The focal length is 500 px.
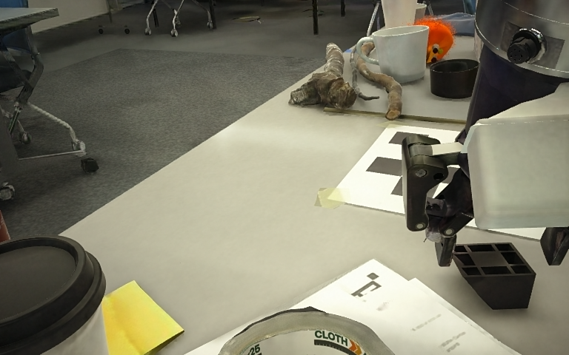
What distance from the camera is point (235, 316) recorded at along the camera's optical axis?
370 millimetres

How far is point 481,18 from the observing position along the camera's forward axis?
22.3 cm

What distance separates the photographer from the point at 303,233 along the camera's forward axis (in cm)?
46.2

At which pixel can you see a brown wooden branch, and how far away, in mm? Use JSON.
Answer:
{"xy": [323, 88], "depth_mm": 735}

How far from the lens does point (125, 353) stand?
13.30 inches

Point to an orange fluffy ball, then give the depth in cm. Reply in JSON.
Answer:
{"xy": [439, 33], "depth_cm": 86.2}

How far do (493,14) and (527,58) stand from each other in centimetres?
2.8

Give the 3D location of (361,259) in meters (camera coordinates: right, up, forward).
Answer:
(0.065, -0.069, 0.420)

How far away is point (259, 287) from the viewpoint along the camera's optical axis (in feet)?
1.306

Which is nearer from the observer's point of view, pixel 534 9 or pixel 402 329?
pixel 534 9

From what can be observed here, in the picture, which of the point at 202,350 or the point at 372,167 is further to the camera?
the point at 372,167

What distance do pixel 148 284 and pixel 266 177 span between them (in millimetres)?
201

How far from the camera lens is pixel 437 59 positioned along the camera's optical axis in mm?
910

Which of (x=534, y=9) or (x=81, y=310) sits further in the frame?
(x=81, y=310)

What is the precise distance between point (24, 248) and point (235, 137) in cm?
43.0

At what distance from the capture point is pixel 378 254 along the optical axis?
1.396 ft

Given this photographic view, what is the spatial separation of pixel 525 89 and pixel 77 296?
0.222m

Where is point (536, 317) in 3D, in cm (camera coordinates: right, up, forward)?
(17.4, -9.7, 34.8)

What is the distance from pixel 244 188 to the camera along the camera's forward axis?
0.546 metres
